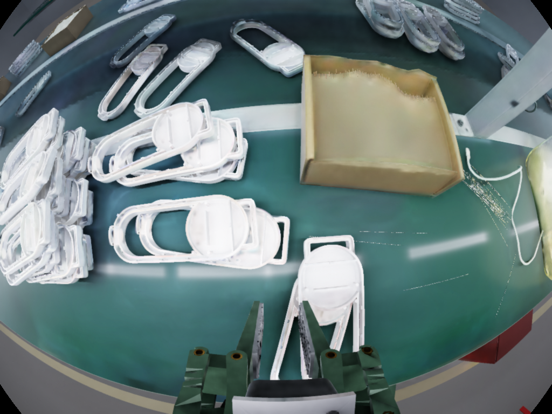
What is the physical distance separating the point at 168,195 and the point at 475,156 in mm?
451

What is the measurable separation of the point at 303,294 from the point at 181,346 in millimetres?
155

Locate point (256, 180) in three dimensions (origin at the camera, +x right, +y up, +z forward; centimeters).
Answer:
(-2.1, 3.0, 24.9)

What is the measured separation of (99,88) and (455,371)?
191.9 centimetres

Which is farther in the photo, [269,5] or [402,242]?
[269,5]

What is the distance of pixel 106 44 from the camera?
339 mm

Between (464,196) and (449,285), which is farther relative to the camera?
(464,196)

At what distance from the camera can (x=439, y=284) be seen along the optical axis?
218 mm

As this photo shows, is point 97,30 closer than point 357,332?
No

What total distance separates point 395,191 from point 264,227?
0.514 ft

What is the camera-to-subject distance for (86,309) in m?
0.22

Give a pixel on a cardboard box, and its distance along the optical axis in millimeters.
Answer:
[357,114], 209 millimeters

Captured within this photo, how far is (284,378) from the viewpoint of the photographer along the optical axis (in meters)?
0.20

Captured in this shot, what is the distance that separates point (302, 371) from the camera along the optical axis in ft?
0.59

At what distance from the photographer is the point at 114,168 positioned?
0.23 meters

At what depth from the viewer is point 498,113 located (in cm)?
19.3

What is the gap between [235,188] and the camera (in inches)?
9.74

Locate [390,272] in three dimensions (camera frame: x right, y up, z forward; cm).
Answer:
(12.9, -7.4, 22.5)
